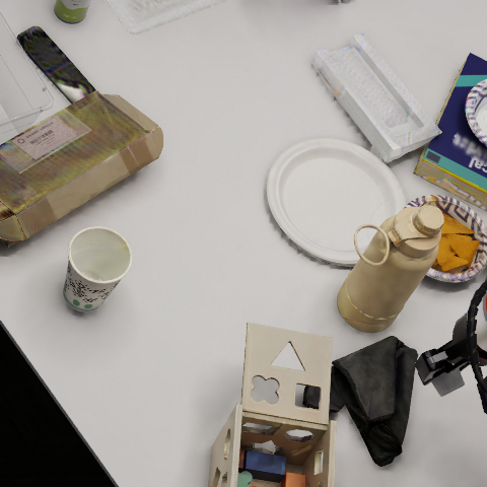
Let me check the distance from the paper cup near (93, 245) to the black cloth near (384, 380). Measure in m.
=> 0.5
